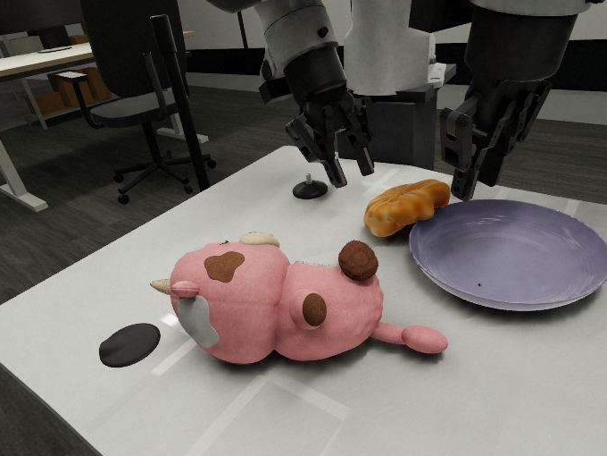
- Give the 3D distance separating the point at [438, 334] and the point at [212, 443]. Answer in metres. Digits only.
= 0.197
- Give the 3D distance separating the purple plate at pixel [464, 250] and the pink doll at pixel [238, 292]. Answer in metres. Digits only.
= 0.280
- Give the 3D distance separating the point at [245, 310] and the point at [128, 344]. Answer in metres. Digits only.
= 0.165
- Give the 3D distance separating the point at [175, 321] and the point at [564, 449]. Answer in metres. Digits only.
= 0.356
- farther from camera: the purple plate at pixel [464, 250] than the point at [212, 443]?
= yes
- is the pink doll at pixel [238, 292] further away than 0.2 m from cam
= yes
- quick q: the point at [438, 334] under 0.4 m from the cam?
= yes
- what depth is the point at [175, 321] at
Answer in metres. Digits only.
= 0.442
